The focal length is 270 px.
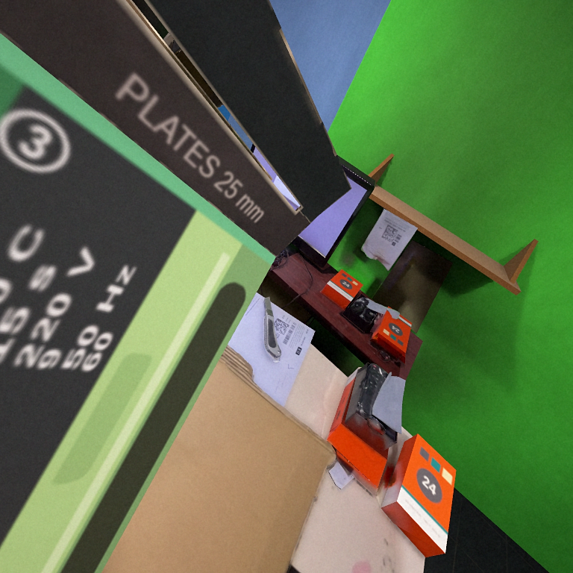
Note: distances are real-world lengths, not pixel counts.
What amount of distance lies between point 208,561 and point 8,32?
0.481 m

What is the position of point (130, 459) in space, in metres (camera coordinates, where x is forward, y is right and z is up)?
(0.134, -0.077, -0.085)

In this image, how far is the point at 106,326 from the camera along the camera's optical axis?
0.331 feet

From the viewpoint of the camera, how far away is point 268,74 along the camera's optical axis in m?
0.091

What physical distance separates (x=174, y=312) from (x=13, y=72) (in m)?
0.086

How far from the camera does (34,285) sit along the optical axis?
8.1cm

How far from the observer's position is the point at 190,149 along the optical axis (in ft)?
0.317

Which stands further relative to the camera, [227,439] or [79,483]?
[227,439]

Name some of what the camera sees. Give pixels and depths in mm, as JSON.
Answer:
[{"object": "open orange box", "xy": [371, 465], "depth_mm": 496}, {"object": "utility knife", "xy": [271, 342], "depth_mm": 626}, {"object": "open container", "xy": [378, 442], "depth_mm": 501}]

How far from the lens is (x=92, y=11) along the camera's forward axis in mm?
65

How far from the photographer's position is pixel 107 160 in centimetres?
8.3

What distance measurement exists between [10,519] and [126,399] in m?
0.052

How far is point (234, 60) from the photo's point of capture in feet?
0.276

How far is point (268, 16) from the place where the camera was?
8.0cm

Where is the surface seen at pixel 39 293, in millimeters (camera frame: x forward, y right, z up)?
(82, -75, -2)

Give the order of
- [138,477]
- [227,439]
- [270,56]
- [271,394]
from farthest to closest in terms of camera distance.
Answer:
[271,394] → [227,439] → [138,477] → [270,56]

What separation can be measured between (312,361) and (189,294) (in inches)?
22.79

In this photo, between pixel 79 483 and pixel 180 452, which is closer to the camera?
pixel 79 483
